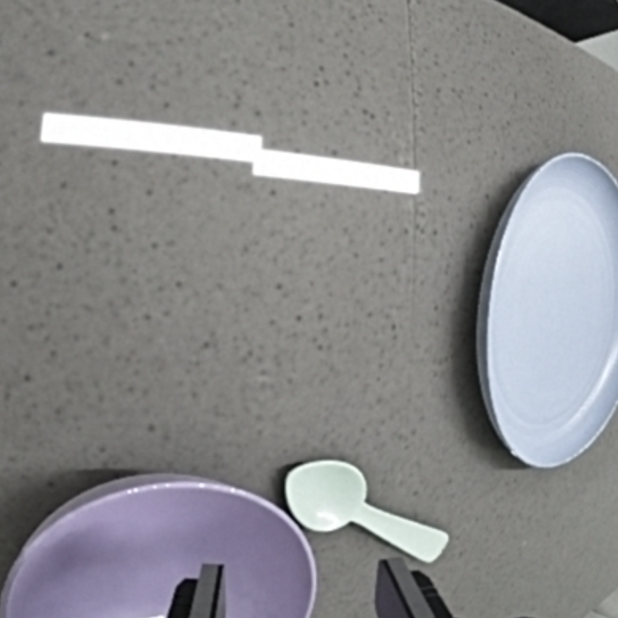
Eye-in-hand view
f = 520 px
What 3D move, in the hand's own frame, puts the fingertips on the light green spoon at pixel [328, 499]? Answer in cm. Right by 2.5 cm, then down by 2.6 cm, then forward by 12.7 cm.
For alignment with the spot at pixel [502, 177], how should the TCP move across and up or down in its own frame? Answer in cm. Right by 15.2 cm, then up by 16.3 cm.
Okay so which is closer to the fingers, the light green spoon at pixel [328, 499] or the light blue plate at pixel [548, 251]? The light green spoon.
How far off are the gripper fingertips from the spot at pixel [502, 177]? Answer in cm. 28.6 cm.
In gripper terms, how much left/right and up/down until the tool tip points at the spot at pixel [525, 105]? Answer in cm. Right by 18.3 cm, then up by 22.0 cm.
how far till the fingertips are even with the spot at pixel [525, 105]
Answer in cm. 19.0 cm.
